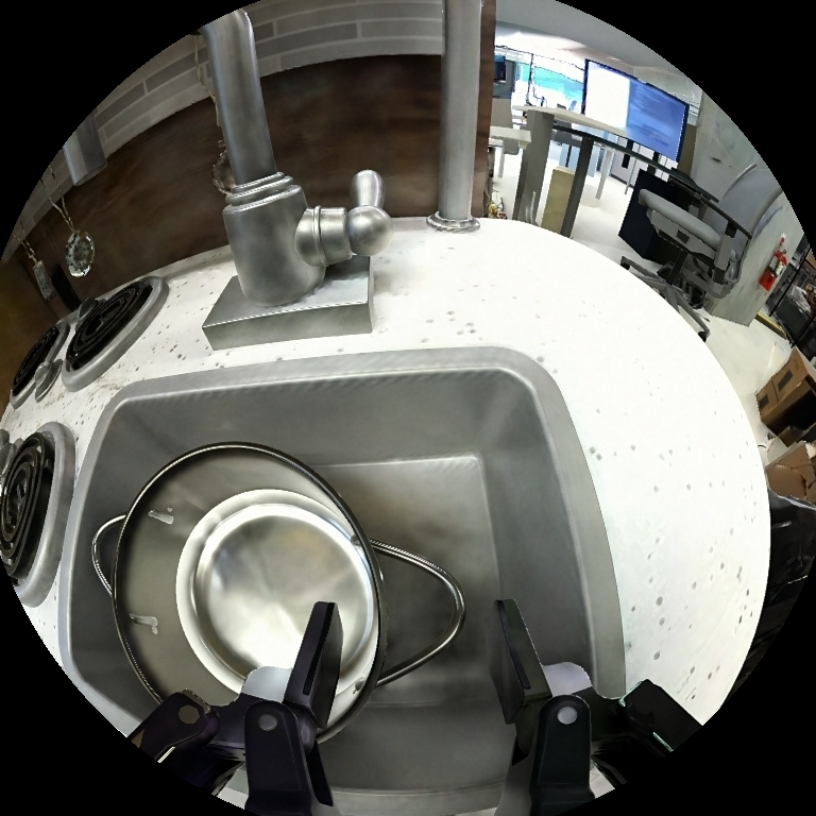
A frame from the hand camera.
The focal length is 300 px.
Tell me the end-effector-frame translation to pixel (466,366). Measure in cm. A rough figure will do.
2 cm right, 8 cm up, 6 cm forward.

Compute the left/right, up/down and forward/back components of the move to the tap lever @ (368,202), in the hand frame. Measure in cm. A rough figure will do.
2 cm left, 16 cm up, 7 cm forward.

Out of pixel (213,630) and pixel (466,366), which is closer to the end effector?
Pixel (466,366).

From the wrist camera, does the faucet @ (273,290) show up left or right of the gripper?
Left.

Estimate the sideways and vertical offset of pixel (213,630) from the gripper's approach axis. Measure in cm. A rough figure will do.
11 cm left, 6 cm down.

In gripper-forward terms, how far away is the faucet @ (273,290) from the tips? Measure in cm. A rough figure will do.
6 cm.

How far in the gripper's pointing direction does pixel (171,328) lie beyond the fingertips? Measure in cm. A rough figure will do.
10 cm.

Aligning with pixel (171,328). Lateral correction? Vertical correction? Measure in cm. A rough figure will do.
16 cm left, 11 cm up.

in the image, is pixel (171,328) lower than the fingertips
No.

